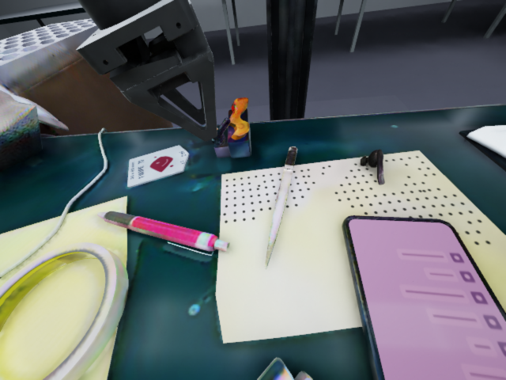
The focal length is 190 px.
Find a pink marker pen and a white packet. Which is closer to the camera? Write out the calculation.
Pink marker pen: pixel (134, 223), depth ~ 16.4 cm
White packet: pixel (145, 166), depth ~ 22.8 cm
Comparison: 16.4 < 22.8
Closer to the camera: pink marker pen
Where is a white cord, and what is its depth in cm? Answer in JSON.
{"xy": [17, 264], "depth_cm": 16.0}
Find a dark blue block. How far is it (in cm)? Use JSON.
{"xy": [239, 127], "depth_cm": 20.8}
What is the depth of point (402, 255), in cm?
12.8
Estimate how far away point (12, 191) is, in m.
0.229
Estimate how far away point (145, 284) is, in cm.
14.4
